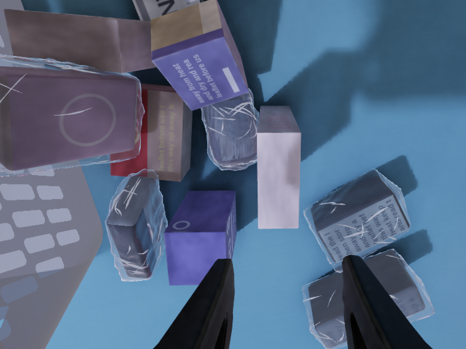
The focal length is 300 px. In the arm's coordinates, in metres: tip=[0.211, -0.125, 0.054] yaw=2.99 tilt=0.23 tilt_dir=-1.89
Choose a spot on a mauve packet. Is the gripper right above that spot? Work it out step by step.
Mauve packet: at (81, 102)
Going straight down, the gripper lands at: (282, 207)
Gap right in the picture ≈ -0.087 m
Gap up in the picture ≈ 0.048 m
Picture right, in the arm's axes = (cos(yaw), sin(yaw)) = (cos(2.99), sin(2.99)) = (-0.989, 0.151)
Picture up, in the arm's axes = (-sin(yaw), cos(yaw)) = (-0.151, -0.989)
Move = gap right * picture right + gap up * picture up = -0.087 * (-0.989, 0.151) + 0.048 * (-0.151, -0.989) = (0.079, -0.061) m
Target = tip + move = (0.211, -0.125) + (0.079, -0.061) = (0.290, -0.186) m
Distance to move = sqrt(0.079^2 + (-0.061)^2) = 0.100 m
Lined up (within 0.02 m)? 0.100 >= 0.02, so no
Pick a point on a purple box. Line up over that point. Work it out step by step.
Purple box: at (188, 257)
Going straight down, the gripper lands at: (282, 207)
Gap right in the picture ≈ -0.052 m
Gap up in the picture ≈ -0.040 m
Picture right, in the arm's axes = (cos(yaw), sin(yaw)) = (cos(2.99), sin(2.99)) = (-0.989, 0.151)
Picture up, in the arm's axes = (-sin(yaw), cos(yaw)) = (-0.151, -0.989)
Move = gap right * picture right + gap up * picture up = -0.052 * (-0.989, 0.151) + (-0.040) * (-0.151, -0.989) = (0.057, 0.032) m
Target = tip + move = (0.211, -0.125) + (0.057, 0.032) = (0.268, -0.093) m
Distance to move = sqrt(0.057^2 + 0.032^2) = 0.065 m
Lined up to begin with (within 0.02 m)? 0.065 >= 0.02, so no
